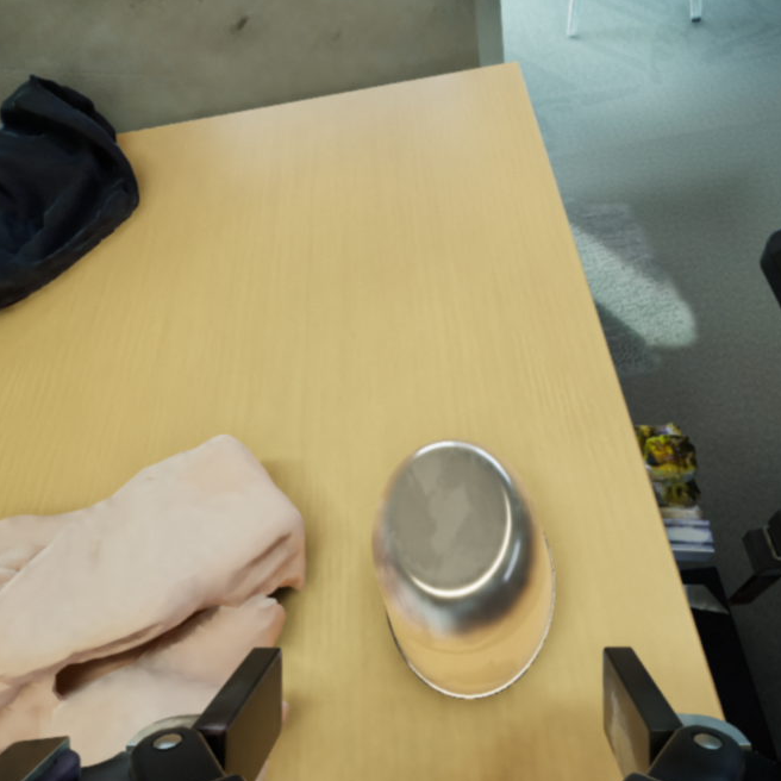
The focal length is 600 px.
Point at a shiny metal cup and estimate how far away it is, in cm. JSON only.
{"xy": [455, 543], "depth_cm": 20.3}
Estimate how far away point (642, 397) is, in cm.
113.9
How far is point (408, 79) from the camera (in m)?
0.495
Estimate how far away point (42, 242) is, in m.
0.411
